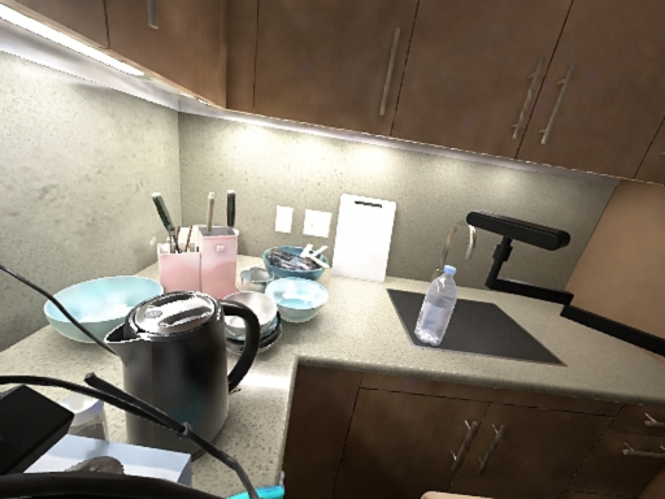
Q: Which is nearer to the camera, would you say: the black electric kettle at [169, 356] or the white cutting board at [376, 230]? Use a full sentence.
A: Of the black electric kettle at [169, 356] and the white cutting board at [376, 230], the one in front from the camera's view is the black electric kettle.
Q: Camera-to-brown kitchen cabinet at [527, 442] range? A rough figure will do. Use a full sentence.
A: From the look of it, the brown kitchen cabinet at [527, 442] is 83 cm from the camera.
Q: Tell me the distance from the viewpoint to the clear water bottle at [438, 309]. A rough figure will do. Use a full sentence.
A: The clear water bottle at [438, 309] appears at a camera distance of 75 cm.
Q: Camera-to-spot at pixel [616, 182] range? A rough figure will do. Use a full sentence.
A: From the lens, the spot at pixel [616, 182] is about 113 cm away.
